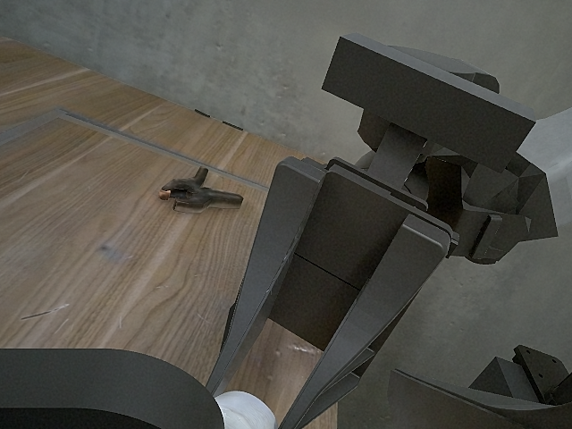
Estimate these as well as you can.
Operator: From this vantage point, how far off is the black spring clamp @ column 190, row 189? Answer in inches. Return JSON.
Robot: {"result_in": 23.3}
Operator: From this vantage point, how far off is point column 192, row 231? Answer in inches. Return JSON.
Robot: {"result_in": 21.4}
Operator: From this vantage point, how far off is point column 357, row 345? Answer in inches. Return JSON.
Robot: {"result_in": 7.0}
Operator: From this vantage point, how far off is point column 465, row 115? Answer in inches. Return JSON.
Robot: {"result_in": 7.1}
